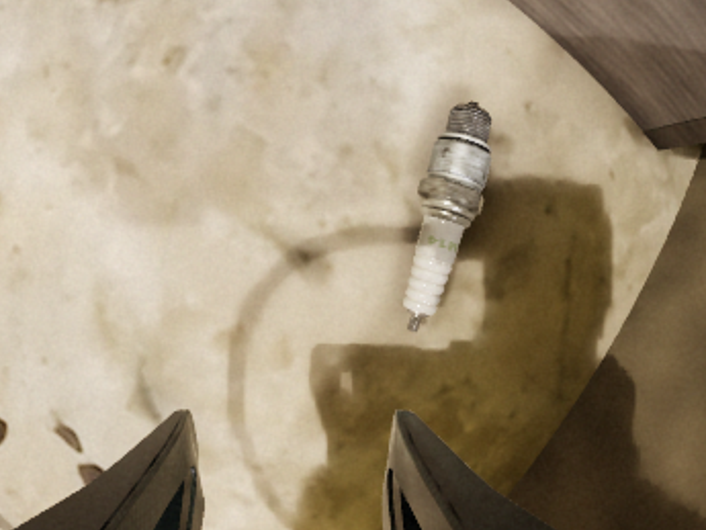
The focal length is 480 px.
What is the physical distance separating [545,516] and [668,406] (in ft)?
0.206

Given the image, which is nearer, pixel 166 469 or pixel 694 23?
pixel 166 469

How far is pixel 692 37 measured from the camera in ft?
0.369

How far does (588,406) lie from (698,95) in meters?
0.128

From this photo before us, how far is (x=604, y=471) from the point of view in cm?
14.8

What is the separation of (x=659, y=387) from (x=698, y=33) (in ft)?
0.398

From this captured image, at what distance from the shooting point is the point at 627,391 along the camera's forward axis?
0.162 meters

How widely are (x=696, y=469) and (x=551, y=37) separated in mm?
163

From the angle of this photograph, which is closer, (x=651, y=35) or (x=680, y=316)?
(x=651, y=35)

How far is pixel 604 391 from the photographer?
17.3 centimetres

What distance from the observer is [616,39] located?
0.460 feet

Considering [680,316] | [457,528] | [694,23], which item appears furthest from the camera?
[680,316]

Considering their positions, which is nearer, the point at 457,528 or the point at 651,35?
the point at 457,528

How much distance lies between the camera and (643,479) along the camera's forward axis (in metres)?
0.131

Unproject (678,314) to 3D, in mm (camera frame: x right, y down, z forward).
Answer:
(130, 18, 158)

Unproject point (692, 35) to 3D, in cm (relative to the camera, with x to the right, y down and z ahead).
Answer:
(10.9, -7.1, 11.2)

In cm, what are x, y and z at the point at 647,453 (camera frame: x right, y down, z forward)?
(10.5, 6.4, 13.6)

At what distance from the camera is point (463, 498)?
61 millimetres

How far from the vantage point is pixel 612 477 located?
0.470ft

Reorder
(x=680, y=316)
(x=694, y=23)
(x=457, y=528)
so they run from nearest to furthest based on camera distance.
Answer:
(x=457, y=528)
(x=694, y=23)
(x=680, y=316)

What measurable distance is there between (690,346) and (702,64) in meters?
0.098

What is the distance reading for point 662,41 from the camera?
0.125 m

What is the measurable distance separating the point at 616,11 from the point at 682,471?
15.0cm
